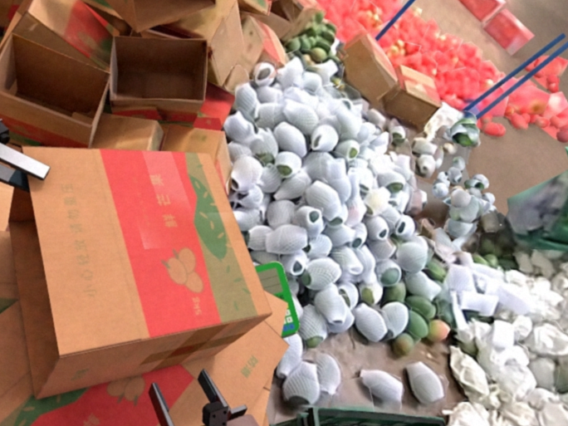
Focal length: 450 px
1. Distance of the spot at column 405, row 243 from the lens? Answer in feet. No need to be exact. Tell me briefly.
7ft from the camera.
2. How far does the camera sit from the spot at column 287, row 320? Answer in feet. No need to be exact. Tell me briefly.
Depth: 5ft.
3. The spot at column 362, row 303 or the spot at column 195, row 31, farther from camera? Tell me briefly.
The spot at column 362, row 303 is further away.
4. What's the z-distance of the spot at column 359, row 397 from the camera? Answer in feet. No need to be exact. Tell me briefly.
I'd say 5ft.
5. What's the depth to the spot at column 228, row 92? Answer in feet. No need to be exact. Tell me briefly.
It's roughly 6ft from the lens.
